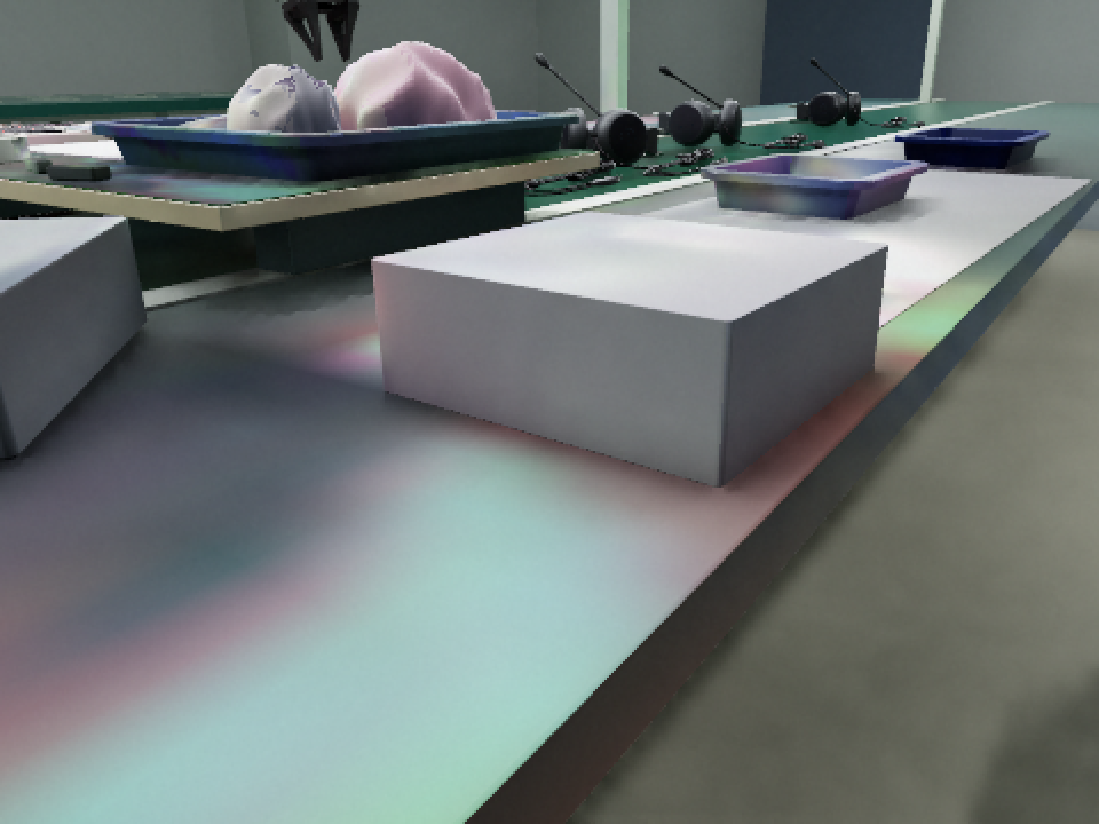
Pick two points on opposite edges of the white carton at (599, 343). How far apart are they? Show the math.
Actual size ≈ 21.7 cm
Opposite edges: (378, 319), (867, 372)
Apparent size = √((867 - 378)² + (372 - 319)²) = 492 px
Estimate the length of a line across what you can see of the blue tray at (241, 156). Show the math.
Actual size ≈ 36.5 cm
Opposite edges: (119, 151), (560, 142)
Apparent size = √((560 - 119)² + (151 - 142)²) = 441 px
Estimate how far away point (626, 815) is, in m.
1.057
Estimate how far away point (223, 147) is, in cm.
62.5
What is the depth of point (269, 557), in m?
0.259
